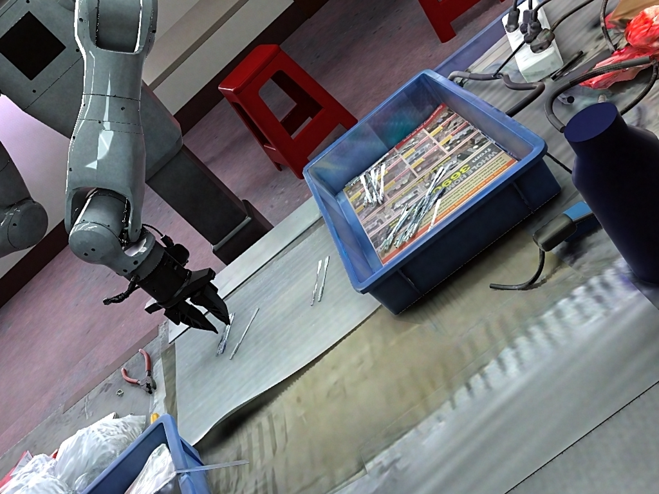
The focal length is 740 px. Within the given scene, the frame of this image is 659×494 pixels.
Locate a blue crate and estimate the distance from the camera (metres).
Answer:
[439,247], 0.950 metres

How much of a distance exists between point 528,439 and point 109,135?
2.331 feet

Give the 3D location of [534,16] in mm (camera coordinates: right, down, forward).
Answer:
(322, -363, 1168)

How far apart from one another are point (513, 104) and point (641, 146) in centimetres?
51.7

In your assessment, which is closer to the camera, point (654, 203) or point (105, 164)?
point (654, 203)

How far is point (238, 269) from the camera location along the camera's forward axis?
1.397 meters

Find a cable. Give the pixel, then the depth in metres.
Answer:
(617,66), 0.969 metres

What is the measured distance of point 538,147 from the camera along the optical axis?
907mm

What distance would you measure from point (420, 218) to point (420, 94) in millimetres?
293

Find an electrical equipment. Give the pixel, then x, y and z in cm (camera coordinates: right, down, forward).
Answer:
(533, 27), at (32.1, -34.5, 117.0)

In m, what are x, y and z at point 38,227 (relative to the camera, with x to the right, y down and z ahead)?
(-0.611, -0.041, 1.559)

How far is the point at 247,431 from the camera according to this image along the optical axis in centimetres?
103.5

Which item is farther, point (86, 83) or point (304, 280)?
point (304, 280)

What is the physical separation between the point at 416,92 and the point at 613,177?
2.155 ft

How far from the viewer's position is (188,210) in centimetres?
153.3

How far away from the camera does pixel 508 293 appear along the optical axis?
882 mm

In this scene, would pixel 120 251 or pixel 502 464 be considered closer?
pixel 502 464

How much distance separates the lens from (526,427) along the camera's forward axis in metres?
0.735

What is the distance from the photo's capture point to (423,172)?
1194 millimetres

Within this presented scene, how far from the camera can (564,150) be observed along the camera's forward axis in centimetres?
100.1
